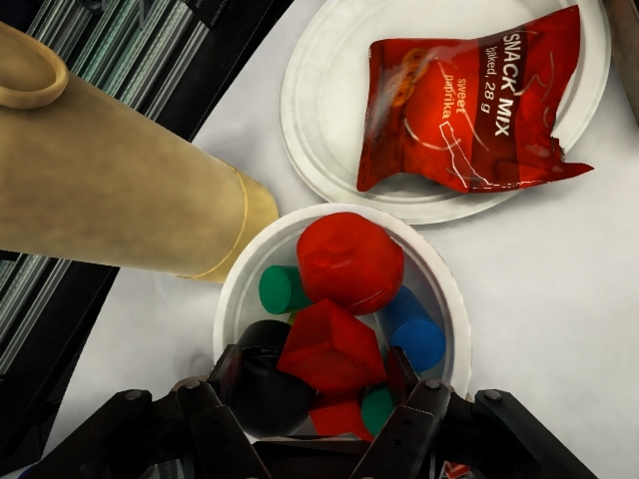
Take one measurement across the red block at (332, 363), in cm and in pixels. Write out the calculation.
Physical size ≈ 4.4 cm
Edge pixels: (318, 391), (357, 318)
Size in pixels = sqrt((357 - 318)^2 + (391 - 318)^2) = 83 px
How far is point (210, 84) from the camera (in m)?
0.368
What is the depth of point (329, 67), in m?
0.316
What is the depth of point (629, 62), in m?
0.213
